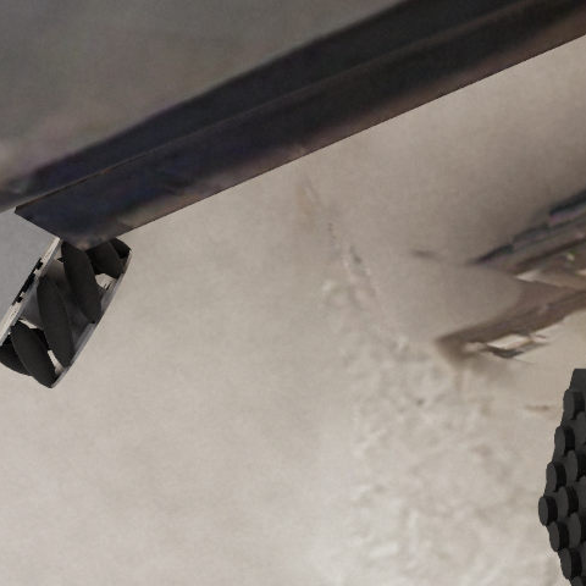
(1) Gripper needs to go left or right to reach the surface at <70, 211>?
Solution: left
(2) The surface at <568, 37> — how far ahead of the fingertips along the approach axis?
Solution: ~14.3 cm
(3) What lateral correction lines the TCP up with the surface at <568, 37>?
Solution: 10.1 cm to the right
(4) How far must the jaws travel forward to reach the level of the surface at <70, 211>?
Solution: ~14.7 cm
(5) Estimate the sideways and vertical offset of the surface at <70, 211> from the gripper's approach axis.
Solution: 1.8 cm to the left / 5.6 cm down
